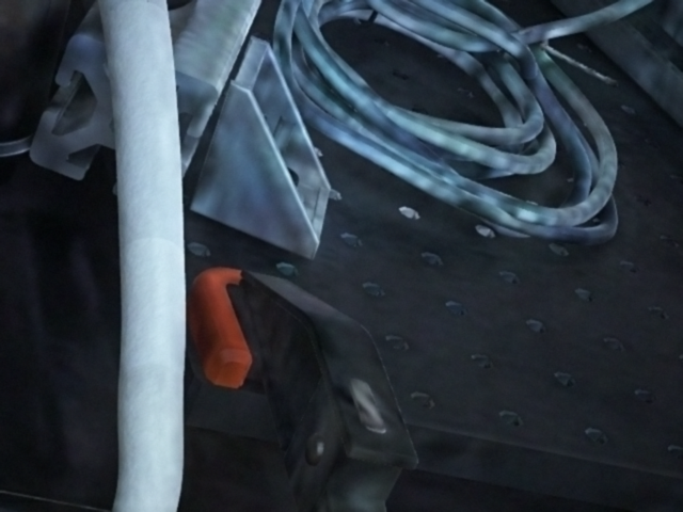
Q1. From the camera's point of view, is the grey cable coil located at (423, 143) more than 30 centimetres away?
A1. Yep.

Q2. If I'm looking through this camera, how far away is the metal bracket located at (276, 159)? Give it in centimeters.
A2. 55.2 centimetres.

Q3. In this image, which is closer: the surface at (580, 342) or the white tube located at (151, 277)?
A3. The white tube located at (151, 277).

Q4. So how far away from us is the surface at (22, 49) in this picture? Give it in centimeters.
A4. 53.6 centimetres.

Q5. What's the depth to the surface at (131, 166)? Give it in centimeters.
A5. 49.3 centimetres.

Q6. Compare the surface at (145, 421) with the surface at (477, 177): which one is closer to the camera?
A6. The surface at (145, 421).

